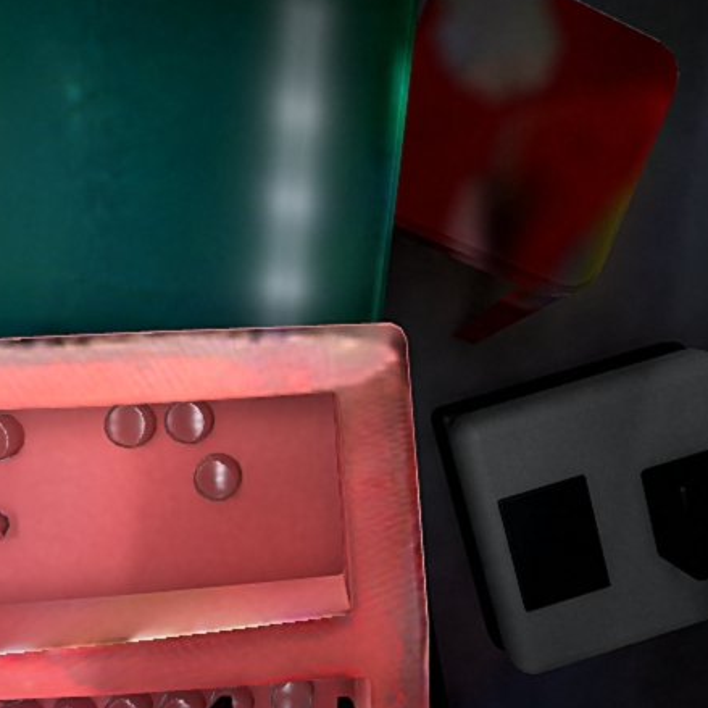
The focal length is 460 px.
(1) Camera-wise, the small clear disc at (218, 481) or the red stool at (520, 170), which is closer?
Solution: The small clear disc.
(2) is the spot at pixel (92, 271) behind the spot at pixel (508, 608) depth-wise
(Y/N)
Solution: N.
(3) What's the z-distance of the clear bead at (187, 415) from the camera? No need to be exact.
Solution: 5 inches.
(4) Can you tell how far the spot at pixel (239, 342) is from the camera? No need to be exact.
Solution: 5 inches.
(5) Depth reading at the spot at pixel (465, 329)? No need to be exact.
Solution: 33 inches.
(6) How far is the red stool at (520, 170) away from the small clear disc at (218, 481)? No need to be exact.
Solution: 18 inches.
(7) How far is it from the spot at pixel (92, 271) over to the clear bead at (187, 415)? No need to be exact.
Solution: 2 inches.
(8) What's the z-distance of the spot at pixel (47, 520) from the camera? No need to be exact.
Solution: 5 inches.
